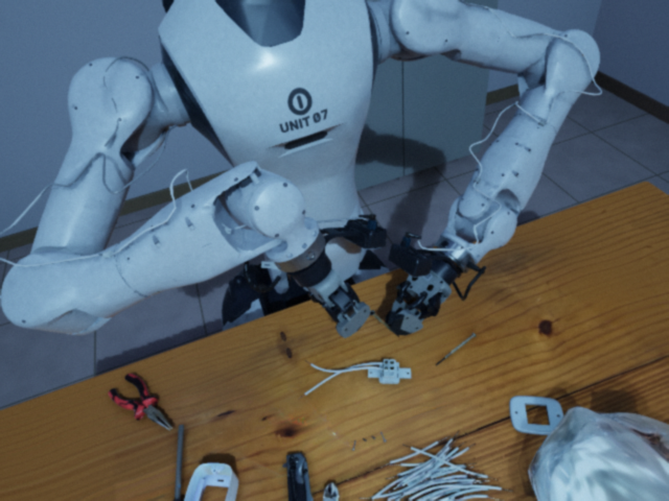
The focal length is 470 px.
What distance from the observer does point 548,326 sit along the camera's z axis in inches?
35.58

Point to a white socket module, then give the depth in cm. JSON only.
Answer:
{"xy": [387, 370], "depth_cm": 84.6}

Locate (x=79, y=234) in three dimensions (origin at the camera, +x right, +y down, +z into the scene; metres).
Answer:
(-0.343, -0.022, 0.636)

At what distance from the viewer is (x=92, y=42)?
1998 millimetres

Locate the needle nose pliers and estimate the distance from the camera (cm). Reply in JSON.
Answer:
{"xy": [152, 411], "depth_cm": 85.0}

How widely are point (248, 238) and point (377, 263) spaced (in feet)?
3.449

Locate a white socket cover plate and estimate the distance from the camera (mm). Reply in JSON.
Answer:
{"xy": [522, 401], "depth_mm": 800}

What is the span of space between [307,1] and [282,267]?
0.365 m

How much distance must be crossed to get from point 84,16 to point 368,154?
1.336 metres

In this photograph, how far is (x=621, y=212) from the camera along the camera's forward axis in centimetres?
109.5

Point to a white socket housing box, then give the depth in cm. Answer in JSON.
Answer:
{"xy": [199, 481], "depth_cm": 75.7}

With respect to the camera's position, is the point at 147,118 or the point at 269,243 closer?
the point at 269,243

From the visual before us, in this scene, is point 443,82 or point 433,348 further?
point 443,82

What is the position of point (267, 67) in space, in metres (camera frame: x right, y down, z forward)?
(-0.091, -0.247, 0.635)

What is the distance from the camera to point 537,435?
76.3 centimetres

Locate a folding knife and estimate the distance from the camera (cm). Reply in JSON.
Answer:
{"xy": [295, 478], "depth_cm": 74.5}

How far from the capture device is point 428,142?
7.753 ft

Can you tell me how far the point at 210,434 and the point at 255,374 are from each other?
13.2 cm

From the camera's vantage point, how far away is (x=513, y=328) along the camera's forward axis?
909mm

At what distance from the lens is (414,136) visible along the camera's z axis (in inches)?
90.88

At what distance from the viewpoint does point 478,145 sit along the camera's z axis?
249.4 cm

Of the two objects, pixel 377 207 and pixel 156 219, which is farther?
pixel 377 207
